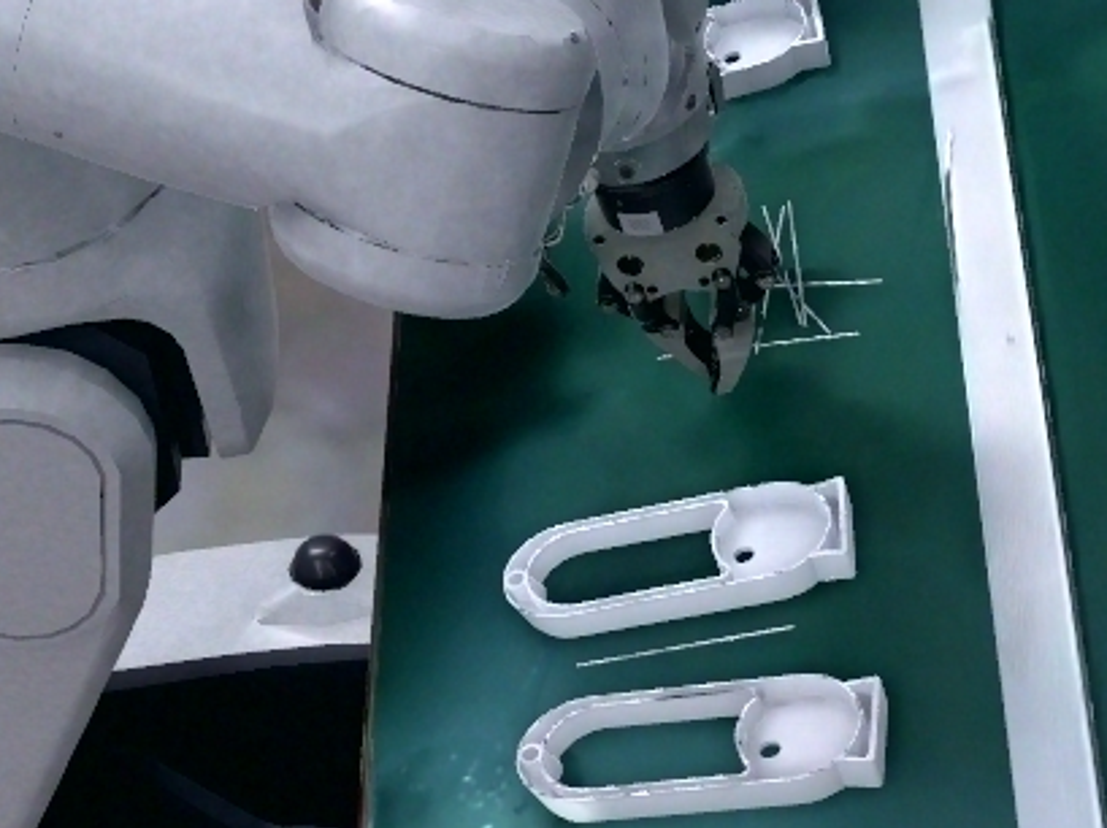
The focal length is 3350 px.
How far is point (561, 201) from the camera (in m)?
1.274
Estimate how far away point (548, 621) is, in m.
1.605
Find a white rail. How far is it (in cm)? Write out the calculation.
Location: (1043, 602)
Edges: (990, 591), (1073, 579)
Apparent size = √((1073 − 990)² + (591 − 579)²) = 84 px
Actual size ≈ 3.9 cm
Depth = focal length × actual size ÷ apparent size = 3350 × 3.9 ÷ 84 = 155.5 cm
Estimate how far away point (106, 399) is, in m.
1.650
